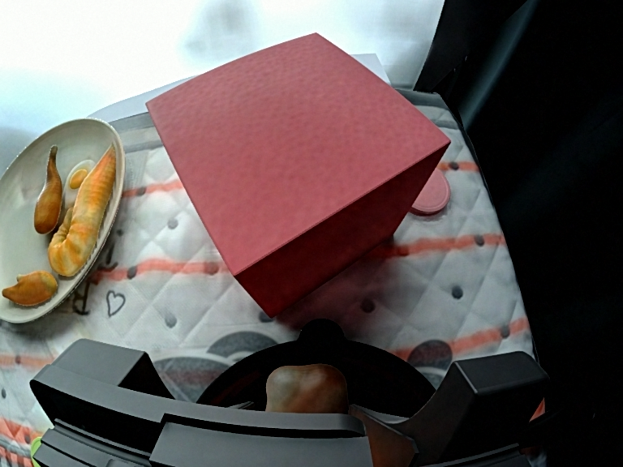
After a 10 centimetres push forward along its pointing axis, is the end effector still shy of the orange striped shrimp at 89,212?
Answer: no
After a 3 centimetres push forward along its pointing axis, is the end effector still shy of the point at 410,374?
Answer: no
After a 2.9 centimetres push forward along its pointing axis, is the end effector still shy of the point at 252,381?
Answer: no
After a 6 centimetres push forward along its pointing axis, is the end effector still shy of the brown chicken at 53,183?
Answer: yes
Is the orange striped shrimp at 89,212 leftward or rightward of the gripper?
Answer: It's left for the orange striped shrimp at 89,212.
gripper axis vs the point at 410,374: inside 2.8 centimetres?
Answer: no
how do i move the hand so it points straight at the brown chicken at 53,183, left/right and up/down
I need it in cm.
Answer: Translate 22.0 centimetres to the left and 11.7 centimetres up.
